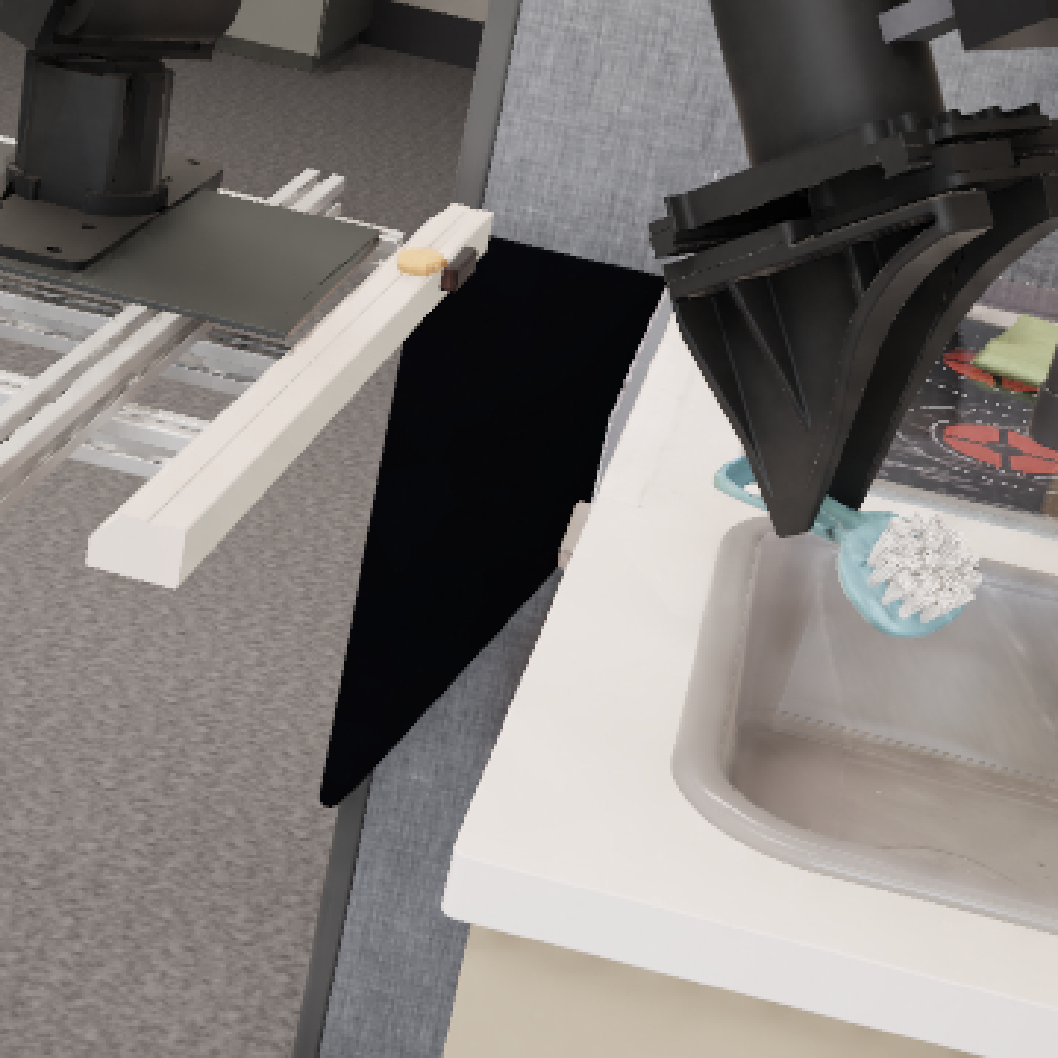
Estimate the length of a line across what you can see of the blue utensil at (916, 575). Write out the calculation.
Physical size: about 4.0 cm
Endpoints: (837, 562), (978, 585)
Apparent size = sqrt((978 - 837)^2 + (585 - 562)^2) = 143 px
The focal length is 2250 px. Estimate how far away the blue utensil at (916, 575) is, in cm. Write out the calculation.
Distance from the camera = focal length * physical size / apparent size = 2250 * 4.0 / 143 = 62.9 cm
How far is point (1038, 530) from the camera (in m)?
0.842
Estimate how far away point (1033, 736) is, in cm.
78.7
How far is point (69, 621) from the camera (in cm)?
203.6
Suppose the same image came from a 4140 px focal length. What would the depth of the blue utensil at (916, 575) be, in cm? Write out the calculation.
Distance from the camera = focal length * physical size / apparent size = 4140 * 4.0 / 143 = 115.8 cm
